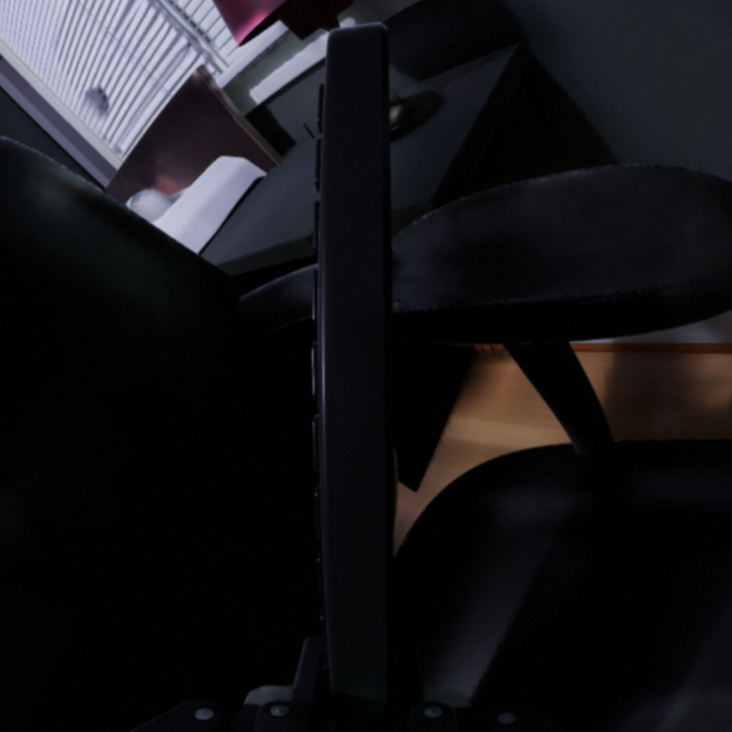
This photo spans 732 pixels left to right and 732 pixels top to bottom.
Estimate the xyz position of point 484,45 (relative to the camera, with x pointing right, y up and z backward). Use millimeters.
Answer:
(155, 424, -486)

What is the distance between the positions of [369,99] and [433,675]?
396 mm

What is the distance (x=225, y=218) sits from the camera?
2.503ft

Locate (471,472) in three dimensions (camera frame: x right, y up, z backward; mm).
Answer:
(105, -108, -440)

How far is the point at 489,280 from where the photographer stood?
0.216 m

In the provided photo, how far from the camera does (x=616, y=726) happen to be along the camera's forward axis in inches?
8.08

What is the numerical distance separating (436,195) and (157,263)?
22.5 centimetres

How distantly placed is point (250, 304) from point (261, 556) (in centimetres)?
19.6

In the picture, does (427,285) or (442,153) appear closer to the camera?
(427,285)

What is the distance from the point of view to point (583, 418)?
31.3 centimetres

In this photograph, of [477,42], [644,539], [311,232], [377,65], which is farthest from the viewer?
[477,42]

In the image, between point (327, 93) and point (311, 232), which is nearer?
point (327, 93)

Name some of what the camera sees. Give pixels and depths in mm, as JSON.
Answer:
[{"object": "black keyboard", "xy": [361, 224], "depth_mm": 98}]

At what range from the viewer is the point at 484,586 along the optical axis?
1.113 ft

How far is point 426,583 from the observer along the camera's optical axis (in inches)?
14.99

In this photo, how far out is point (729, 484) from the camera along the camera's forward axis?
252 millimetres

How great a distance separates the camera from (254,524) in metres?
0.319

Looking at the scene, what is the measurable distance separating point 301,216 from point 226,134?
417 mm
